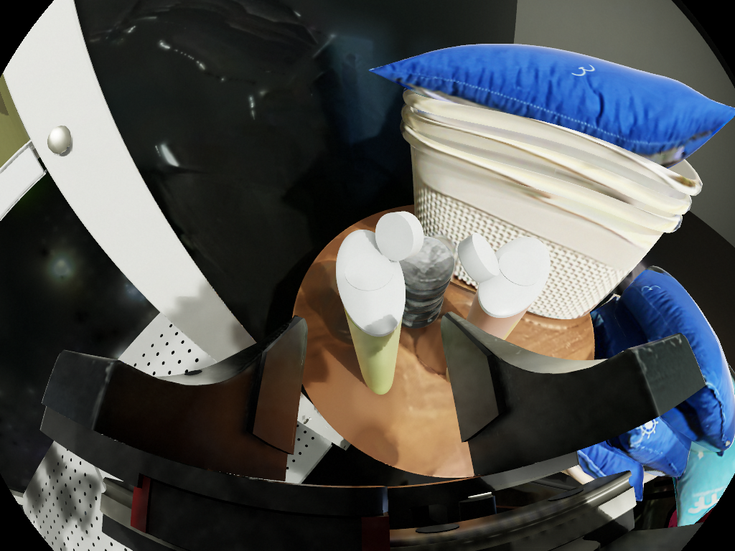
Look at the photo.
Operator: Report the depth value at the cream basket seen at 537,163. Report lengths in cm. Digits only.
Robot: 22.9
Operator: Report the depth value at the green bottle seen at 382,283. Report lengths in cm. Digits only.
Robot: 21.4
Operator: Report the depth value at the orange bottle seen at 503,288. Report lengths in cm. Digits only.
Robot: 20.5
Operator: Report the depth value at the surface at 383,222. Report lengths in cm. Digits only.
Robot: 22.3
